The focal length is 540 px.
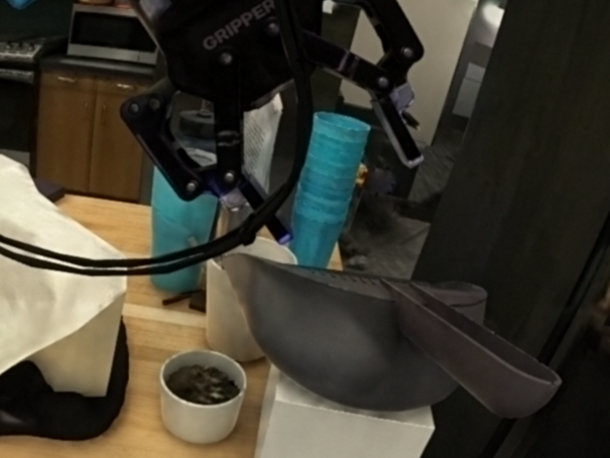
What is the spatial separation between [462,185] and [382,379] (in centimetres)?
73.3

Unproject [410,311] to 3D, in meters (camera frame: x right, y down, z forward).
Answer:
(0.061, 0.047, 0.305)

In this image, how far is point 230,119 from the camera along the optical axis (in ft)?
0.816

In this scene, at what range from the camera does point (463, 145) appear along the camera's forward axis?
1000mm

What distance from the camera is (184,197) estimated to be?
0.858 feet

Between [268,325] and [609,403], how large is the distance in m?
0.759

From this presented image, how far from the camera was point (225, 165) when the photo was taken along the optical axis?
259mm

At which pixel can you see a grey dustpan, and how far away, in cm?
(395, 360), 32.9 cm

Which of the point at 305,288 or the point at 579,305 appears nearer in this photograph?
the point at 305,288

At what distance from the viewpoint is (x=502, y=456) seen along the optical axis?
799 mm

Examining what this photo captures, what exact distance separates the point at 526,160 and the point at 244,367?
0.565m

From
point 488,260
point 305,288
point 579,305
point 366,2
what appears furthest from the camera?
point 488,260

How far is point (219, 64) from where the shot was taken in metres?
0.241

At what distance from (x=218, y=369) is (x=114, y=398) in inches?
4.32

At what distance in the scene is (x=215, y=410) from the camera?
0.461 meters

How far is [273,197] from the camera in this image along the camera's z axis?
8.00 inches

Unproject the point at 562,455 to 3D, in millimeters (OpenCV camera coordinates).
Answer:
(484, 408, 865)
